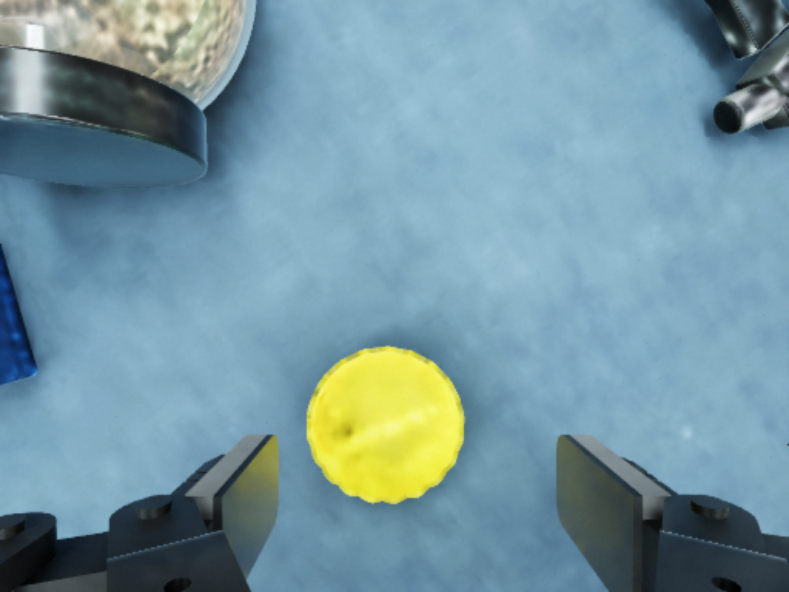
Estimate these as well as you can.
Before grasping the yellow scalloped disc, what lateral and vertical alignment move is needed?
left 1 mm and up 7 mm
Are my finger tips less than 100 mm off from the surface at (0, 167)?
nope
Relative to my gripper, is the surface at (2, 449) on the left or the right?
left
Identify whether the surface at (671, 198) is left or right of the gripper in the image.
right
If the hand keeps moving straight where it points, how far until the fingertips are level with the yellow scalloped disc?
approx. 46 mm
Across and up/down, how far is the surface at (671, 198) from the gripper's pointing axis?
right 90 mm and up 77 mm
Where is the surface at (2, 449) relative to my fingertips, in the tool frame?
left 142 mm, down 10 mm and forward 48 mm
